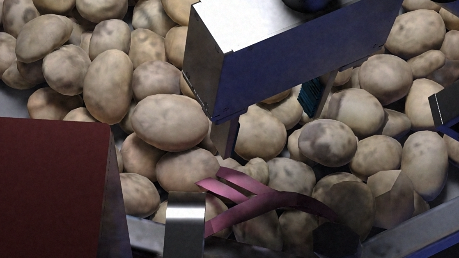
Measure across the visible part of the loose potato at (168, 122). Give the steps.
Actual span ≈ 6.7 cm
Edge pixels: (130, 121), (209, 124)
Span in the image = sqrt((209 - 130)^2 + (124 - 121)^2) = 79 px
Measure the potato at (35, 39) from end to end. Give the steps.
Actual span ≈ 5.5 cm
Edge pixels: (15, 53), (68, 18)
Span in the image = sqrt((68 - 15)^2 + (53 - 18)^2) = 64 px
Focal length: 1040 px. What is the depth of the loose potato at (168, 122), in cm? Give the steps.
Depth = focal length * actual span / span in the image = 1040 * 6.7 / 79 = 88.2 cm
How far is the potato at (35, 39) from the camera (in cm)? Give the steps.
Depth = focal length * actual span / span in the image = 1040 * 5.5 / 64 = 89.4 cm
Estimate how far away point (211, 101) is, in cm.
68.7
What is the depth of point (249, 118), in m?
0.892
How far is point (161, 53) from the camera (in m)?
0.938
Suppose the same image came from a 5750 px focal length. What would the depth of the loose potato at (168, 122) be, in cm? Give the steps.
Depth = focal length * actual span / span in the image = 5750 * 6.7 / 79 = 487.7 cm
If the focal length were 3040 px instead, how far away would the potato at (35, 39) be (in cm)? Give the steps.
Depth = focal length * actual span / span in the image = 3040 * 5.5 / 64 = 261.2 cm
